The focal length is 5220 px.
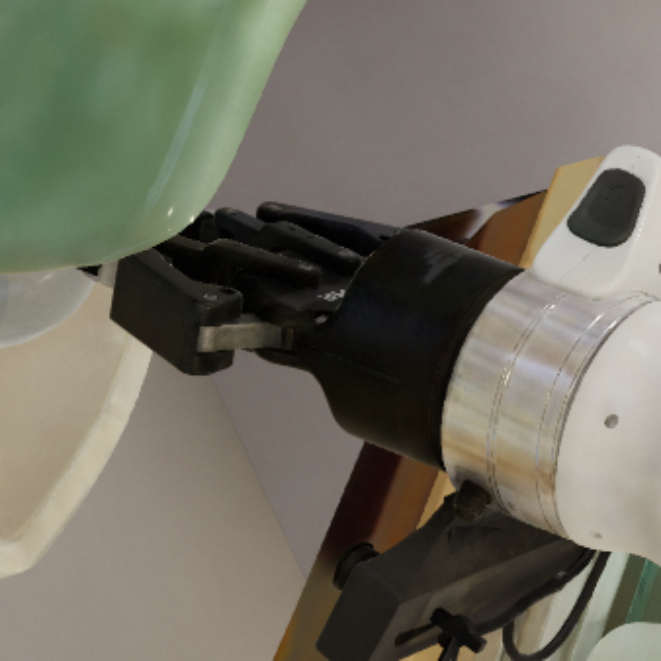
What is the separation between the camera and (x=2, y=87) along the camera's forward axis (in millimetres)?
1782

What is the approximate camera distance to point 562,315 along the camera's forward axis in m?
1.745

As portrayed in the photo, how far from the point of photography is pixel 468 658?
7.846 ft

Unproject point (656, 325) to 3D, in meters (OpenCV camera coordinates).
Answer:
(0.108, -0.002, 1.739)

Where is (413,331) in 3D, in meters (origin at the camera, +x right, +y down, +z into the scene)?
(0.028, 0.000, 1.768)

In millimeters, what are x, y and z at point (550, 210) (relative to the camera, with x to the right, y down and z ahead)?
(108, -59, 2556)

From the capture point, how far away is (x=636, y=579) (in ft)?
8.181

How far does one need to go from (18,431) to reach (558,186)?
59.9cm

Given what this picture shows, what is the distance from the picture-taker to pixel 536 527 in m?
1.773

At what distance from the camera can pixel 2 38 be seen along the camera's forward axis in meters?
1.791

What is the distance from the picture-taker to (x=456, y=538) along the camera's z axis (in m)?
1.787

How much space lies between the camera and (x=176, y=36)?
1.742 m

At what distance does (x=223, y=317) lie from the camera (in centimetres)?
178.1
